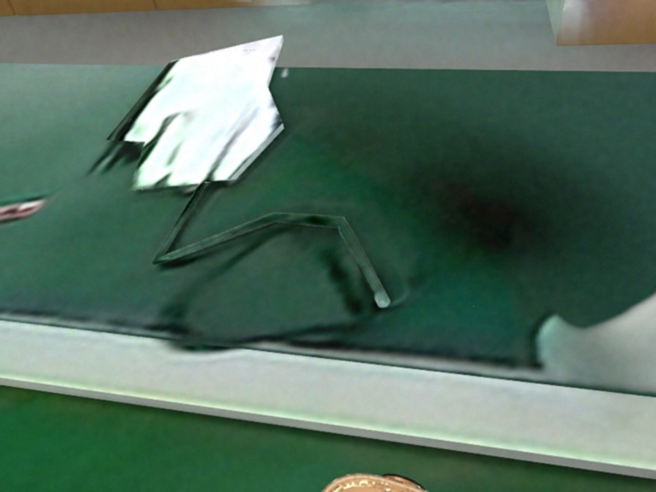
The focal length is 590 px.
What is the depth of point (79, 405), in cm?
29.7
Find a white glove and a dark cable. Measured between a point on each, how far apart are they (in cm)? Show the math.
White glove: pixel (209, 91), depth ≈ 45.4 cm
Dark cable: pixel (383, 300), depth ≈ 30.4 cm
Difference across the image ≈ 18.9 cm
Depth difference = 45.4 - 30.4 = 15.0 cm
Total distance = √(difference across the image² + depth difference²) = √(18.9² + 15.0²) = 24.1 cm
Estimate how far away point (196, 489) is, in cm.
26.2
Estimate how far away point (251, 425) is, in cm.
28.0
